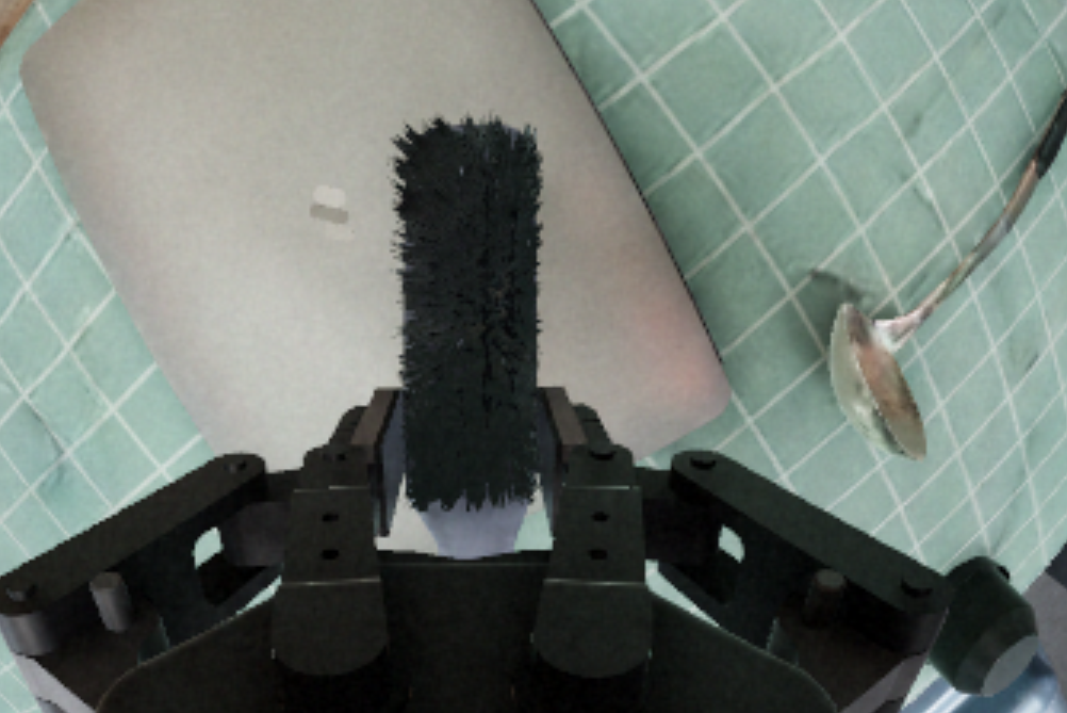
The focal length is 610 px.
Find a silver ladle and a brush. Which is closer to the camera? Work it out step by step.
Silver ladle: pixel (892, 401), depth ≈ 23.8 cm
Brush: pixel (474, 516), depth ≈ 15.5 cm
Depths: 15.5 < 23.8
Answer: brush
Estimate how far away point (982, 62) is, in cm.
22.7
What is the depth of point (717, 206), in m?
0.241
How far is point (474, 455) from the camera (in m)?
0.139
